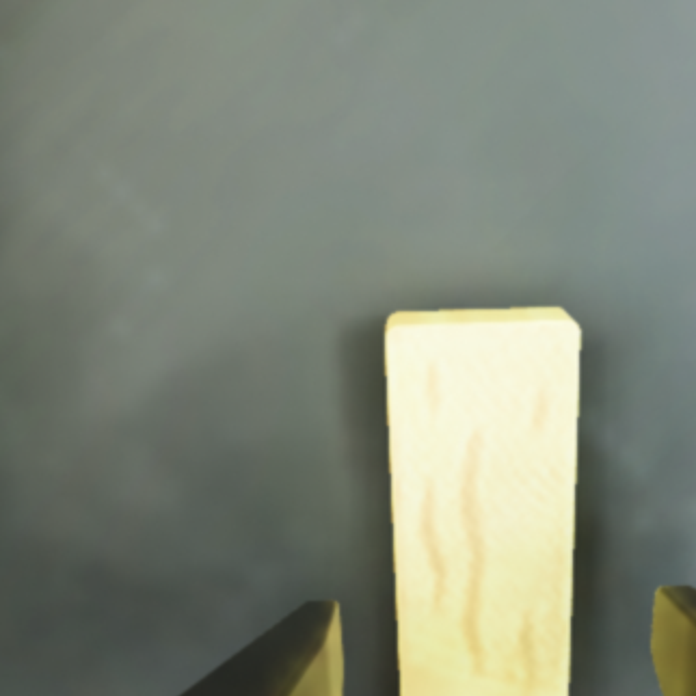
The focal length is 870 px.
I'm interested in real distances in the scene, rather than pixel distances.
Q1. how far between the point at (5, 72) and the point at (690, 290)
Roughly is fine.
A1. 9 centimetres

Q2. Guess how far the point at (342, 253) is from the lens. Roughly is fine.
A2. 12 centimetres

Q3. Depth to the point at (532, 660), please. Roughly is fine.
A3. 12 centimetres

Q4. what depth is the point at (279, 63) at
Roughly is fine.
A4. 12 centimetres

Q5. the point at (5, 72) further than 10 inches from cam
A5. No

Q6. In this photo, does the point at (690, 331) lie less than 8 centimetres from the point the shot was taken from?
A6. No

